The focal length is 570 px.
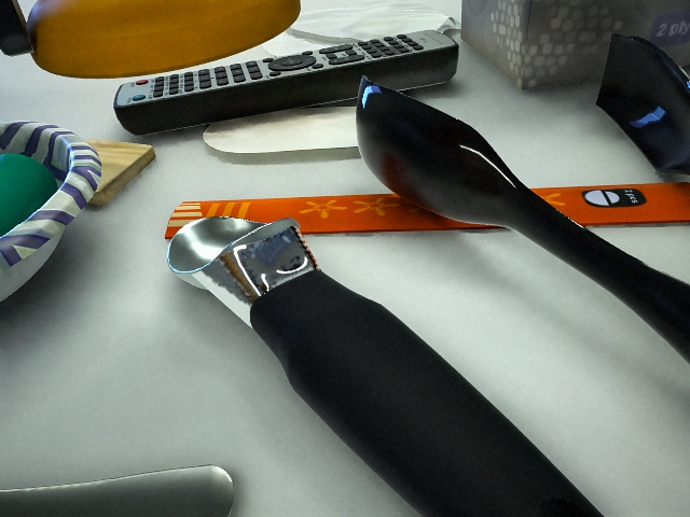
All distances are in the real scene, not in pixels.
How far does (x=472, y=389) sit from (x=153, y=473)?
0.279 ft

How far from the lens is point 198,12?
0.416 ft

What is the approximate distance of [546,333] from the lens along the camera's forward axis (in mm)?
182

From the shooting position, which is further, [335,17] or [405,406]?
[335,17]

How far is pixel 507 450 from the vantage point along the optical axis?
0.415ft

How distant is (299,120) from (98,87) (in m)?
0.17

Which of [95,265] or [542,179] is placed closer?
[95,265]

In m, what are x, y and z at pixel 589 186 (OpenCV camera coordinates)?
(0.105, -0.031, 0.245)

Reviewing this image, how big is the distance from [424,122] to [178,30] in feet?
0.34

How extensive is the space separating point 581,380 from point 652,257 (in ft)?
0.23

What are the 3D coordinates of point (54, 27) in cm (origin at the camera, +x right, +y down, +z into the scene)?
(-6.6, -5.3, 13.0)

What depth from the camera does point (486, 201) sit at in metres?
0.20

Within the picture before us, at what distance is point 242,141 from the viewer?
0.30m

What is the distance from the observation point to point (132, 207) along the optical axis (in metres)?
0.27

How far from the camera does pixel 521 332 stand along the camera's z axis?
0.602 ft

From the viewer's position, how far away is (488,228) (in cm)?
22.9

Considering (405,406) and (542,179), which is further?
(542,179)
